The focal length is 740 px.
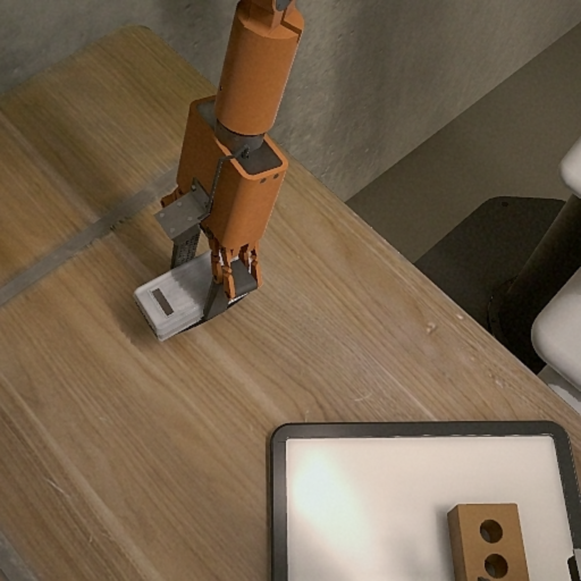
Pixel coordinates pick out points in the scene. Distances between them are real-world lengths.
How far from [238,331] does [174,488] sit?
16.5 centimetres

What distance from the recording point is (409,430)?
691mm

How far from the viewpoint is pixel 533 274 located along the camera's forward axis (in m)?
1.13

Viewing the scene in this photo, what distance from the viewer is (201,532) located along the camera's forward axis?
652 millimetres

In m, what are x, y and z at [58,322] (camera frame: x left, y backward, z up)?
(0.231, -0.739, -0.032)

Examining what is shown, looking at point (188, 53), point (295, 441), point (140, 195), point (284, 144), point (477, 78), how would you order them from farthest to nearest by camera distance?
1. point (477, 78)
2. point (284, 144)
3. point (188, 53)
4. point (140, 195)
5. point (295, 441)

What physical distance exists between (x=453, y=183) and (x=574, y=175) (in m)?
1.02

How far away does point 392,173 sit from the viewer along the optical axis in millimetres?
1928

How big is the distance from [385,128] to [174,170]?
3.277 ft

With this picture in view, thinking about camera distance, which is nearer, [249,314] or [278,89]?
[278,89]

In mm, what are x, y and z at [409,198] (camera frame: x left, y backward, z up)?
(-302, -1894, 236)

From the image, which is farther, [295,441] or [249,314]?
[249,314]

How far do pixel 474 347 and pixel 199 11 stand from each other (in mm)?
599

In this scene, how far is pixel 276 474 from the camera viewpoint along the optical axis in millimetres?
667

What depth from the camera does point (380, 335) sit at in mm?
749

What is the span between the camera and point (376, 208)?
1.87 meters

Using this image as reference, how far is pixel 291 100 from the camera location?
1346 mm
